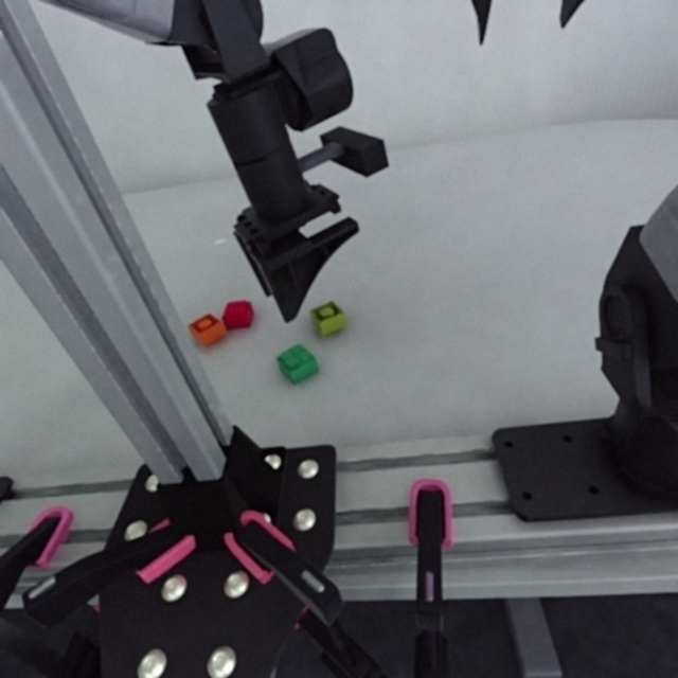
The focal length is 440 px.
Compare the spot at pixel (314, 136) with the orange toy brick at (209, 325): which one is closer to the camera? the orange toy brick at (209, 325)
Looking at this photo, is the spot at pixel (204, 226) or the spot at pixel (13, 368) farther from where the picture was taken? the spot at pixel (204, 226)
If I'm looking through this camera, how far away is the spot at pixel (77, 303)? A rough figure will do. 0.20m
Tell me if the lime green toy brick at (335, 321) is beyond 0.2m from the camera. yes
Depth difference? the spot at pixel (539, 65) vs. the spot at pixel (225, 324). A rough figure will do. 0.38m
